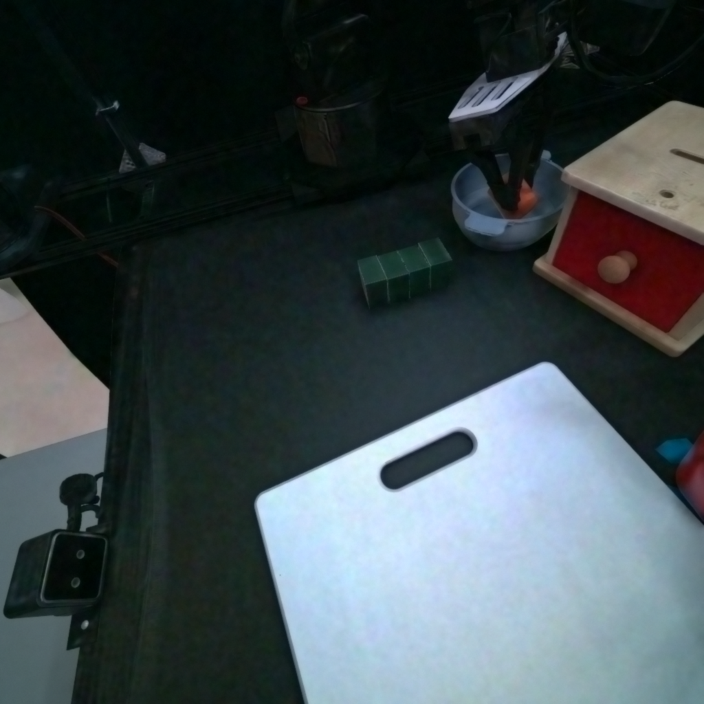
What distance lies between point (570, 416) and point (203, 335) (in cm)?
36.1

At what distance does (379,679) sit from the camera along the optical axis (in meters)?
0.23

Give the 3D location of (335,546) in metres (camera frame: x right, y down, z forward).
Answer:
(-0.012, 0.140, 0.273)

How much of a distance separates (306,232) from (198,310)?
6.62 inches

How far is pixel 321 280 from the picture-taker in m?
0.44

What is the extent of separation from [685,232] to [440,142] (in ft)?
1.18

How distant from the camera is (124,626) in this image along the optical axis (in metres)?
0.27

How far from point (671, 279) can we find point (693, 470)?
146 millimetres

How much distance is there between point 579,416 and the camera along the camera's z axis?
0.30 metres

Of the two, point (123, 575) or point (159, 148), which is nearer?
point (123, 575)

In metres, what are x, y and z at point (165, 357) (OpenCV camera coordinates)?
(-0.199, 0.006, 0.407)

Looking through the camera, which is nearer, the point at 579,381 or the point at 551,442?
the point at 551,442

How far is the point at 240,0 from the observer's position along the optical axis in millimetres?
540

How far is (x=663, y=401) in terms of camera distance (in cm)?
30.4

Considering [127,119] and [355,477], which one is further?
[127,119]

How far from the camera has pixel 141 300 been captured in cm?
46.5

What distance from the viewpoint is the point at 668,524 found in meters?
0.25
